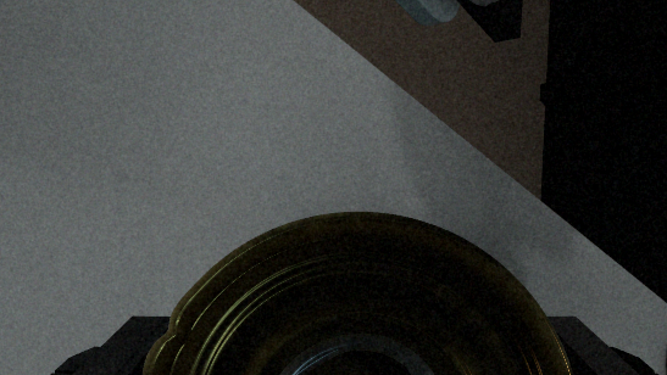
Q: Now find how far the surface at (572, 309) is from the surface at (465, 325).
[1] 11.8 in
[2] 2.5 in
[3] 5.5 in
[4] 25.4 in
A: 4
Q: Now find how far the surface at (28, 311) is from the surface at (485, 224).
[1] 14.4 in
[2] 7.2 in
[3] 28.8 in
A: 1
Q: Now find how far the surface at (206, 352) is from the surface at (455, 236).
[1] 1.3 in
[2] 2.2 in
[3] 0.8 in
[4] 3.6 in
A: 1
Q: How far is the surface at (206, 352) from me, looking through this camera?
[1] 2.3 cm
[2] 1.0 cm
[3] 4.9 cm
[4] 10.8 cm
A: 4
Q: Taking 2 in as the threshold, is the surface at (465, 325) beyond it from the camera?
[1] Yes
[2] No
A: 1
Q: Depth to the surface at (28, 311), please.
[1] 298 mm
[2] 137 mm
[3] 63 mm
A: 1
